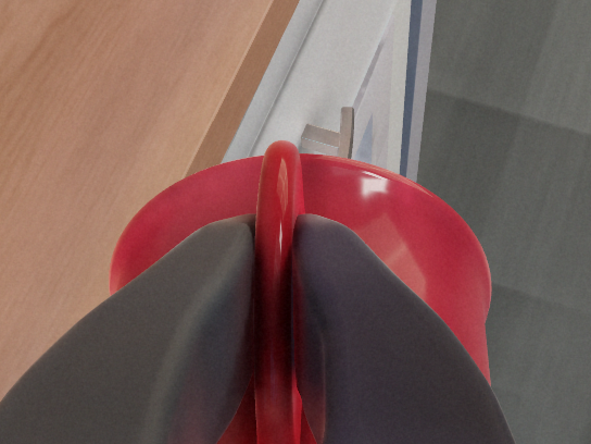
distance camera pixel (80, 15)
1) 36.6 cm 2) 67.8 cm
1) 36.6 cm
Depth ordering question: pixel (215, 45) in front of pixel (590, 296) relative to the camera?
1) Yes 2) No
1) Yes
Tell me how far into the scene pixel (499, 180) sits, measured from the camera.
1) 137.2 cm 2) 66.9 cm
1) 137.2 cm
how far away is pixel (427, 378) from the camera in this shot
1) 16.8 cm 2) 5.0 cm 3) 11.2 cm 4) 7.5 cm
3) 11.2 cm
Report the depth value at pixel (424, 323).
1) 18.2 cm 2) 12.5 cm
2) 12.5 cm
